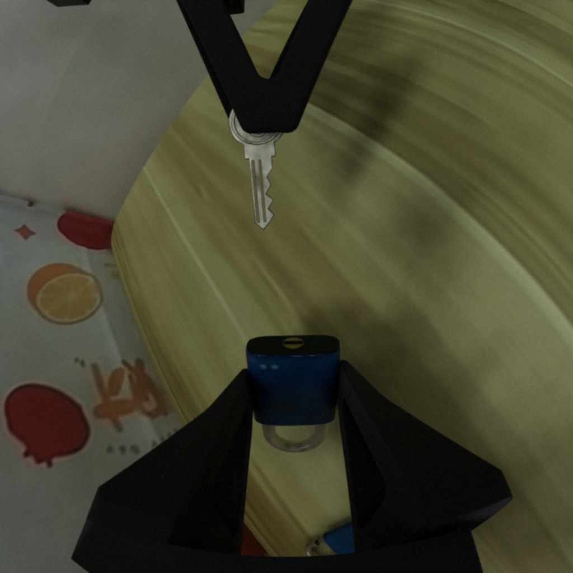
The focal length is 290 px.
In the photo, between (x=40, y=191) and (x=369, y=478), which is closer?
(x=369, y=478)

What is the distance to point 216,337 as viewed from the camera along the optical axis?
21.5 centimetres

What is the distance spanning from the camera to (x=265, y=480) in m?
0.182

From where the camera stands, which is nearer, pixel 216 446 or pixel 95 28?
pixel 216 446

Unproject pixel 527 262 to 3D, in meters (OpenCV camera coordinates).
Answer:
(0.121, -0.012, 0.110)

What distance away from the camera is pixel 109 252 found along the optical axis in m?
0.347

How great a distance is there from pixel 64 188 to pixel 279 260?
31.8 centimetres

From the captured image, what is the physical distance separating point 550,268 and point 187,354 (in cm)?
26.0

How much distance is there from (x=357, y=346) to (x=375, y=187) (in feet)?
0.303

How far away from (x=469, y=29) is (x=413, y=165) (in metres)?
0.132

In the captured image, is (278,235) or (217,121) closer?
(278,235)

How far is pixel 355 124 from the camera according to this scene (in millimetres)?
166

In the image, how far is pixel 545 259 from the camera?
10.5 centimetres

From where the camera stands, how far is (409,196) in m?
0.147

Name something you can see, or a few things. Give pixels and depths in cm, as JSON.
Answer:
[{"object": "blue padlock", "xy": [299, 365], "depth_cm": 9.8}, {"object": "silver key", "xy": [262, 150], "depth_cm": 7.3}]

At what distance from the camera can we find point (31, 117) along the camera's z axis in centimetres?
19.2

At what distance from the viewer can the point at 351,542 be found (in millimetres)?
130

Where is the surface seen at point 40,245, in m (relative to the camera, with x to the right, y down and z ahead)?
(-0.294, -0.048, 0.257)
